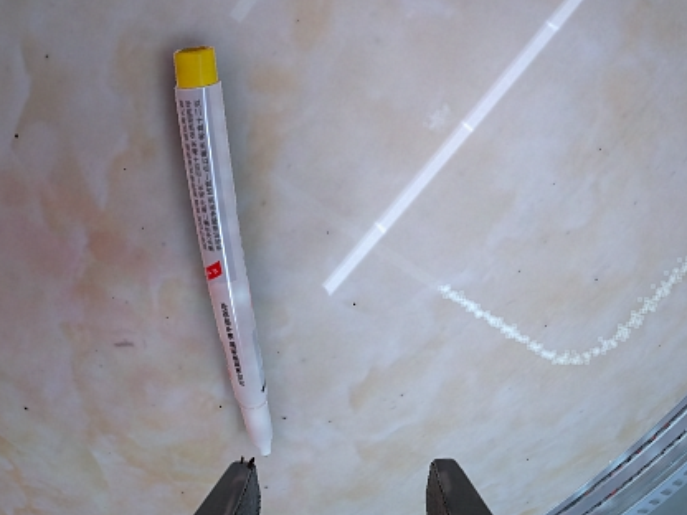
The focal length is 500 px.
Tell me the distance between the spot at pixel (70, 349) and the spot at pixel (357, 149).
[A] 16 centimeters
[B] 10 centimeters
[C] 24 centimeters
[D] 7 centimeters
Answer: B
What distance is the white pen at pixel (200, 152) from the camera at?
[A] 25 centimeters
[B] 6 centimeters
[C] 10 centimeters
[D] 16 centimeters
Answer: C
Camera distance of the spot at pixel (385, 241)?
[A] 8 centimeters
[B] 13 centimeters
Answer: B
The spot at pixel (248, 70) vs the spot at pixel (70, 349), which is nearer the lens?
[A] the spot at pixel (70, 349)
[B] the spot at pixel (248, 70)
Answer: B
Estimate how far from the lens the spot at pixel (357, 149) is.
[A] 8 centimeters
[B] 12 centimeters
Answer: B
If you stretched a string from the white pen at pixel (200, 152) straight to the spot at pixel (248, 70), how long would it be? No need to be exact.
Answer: 2 centimeters.
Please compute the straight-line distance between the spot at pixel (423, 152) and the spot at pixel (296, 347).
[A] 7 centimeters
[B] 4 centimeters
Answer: A
